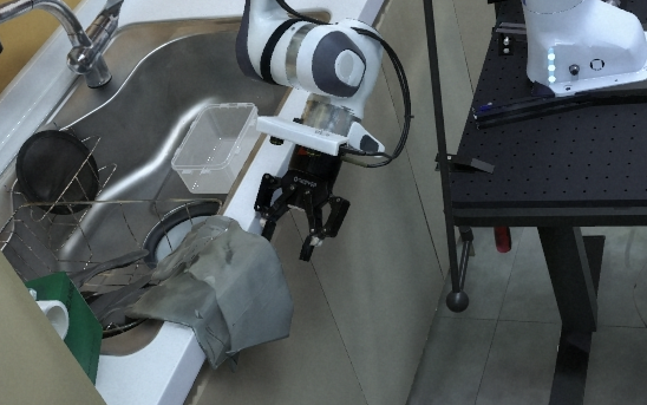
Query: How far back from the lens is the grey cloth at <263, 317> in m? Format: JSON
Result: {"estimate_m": 1.48}
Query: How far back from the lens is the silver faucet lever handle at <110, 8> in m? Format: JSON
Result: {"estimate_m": 2.00}
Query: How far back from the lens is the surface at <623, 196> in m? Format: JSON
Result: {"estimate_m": 1.51}
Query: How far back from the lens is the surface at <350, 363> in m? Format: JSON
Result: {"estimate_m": 1.92}
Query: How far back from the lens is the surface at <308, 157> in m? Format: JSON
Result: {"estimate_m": 1.49}
